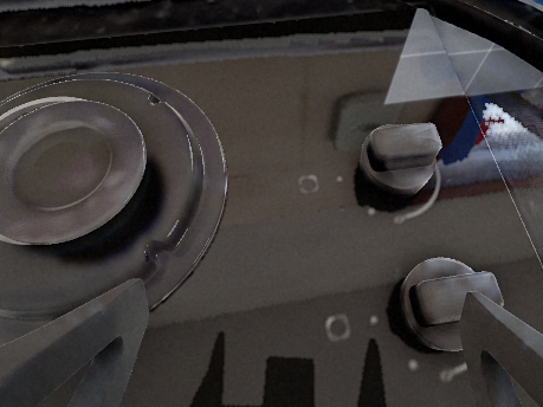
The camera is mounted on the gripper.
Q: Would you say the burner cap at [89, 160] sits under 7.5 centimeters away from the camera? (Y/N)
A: N.
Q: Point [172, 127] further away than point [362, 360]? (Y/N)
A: Y.
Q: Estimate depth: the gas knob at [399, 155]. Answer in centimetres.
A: 17.6 centimeters from the camera.
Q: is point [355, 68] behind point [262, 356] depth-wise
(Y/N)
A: Y.
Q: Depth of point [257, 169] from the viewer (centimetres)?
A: The camera is 21.1 centimeters from point [257, 169].
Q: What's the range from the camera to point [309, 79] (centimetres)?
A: Its depth is about 23.2 centimeters.
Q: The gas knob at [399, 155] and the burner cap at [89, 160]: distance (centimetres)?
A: I'd say 13.4 centimeters.
